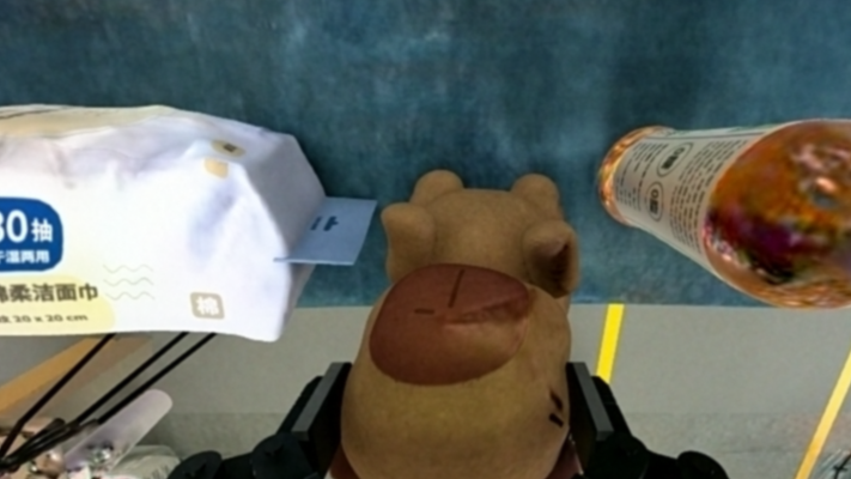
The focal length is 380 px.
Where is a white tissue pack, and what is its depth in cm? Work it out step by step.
Pixel: (253, 220)
Opposite edges: (121, 331), (122, 107)
Apparent size = sqrt((122 - 121)^2 + (331 - 107)^2) = 224 px
Actual size: about 10.8 cm
Depth = focal length * actual size / apparent size = 380 * 10.8 / 224 = 18.3 cm
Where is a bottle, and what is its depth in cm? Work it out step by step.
Pixel: (745, 185)
Opposite edges: (807, 309), (825, 119)
Apparent size = sqrt((825 - 807)^2 + (309 - 119)^2) = 191 px
Actual size: about 5.8 cm
Depth = focal length * actual size / apparent size = 380 * 5.8 / 191 = 11.5 cm
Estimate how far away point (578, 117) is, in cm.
25.9
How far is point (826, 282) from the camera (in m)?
0.107
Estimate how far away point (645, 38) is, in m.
0.243
